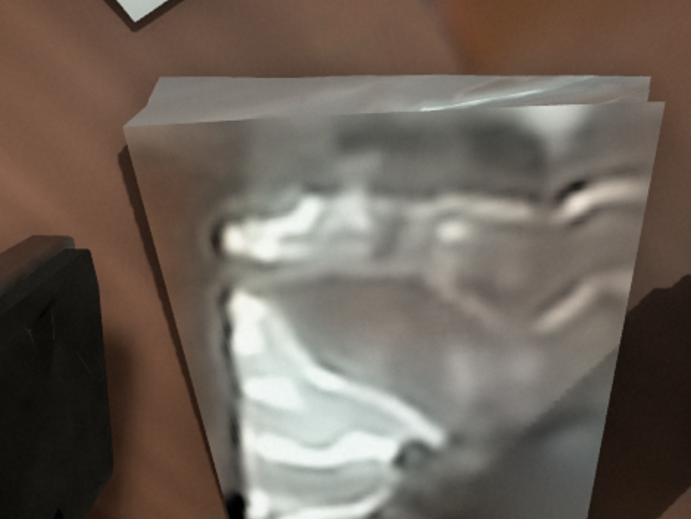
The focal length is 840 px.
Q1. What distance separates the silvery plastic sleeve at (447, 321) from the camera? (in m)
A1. 0.085 m

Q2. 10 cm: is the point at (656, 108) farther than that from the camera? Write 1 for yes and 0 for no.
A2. 0

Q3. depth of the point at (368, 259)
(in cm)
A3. 8.3 cm

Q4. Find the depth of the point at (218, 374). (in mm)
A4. 89 mm

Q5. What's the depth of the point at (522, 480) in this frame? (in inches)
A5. 3.6 in

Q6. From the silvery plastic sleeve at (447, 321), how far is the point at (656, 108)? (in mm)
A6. 29 mm

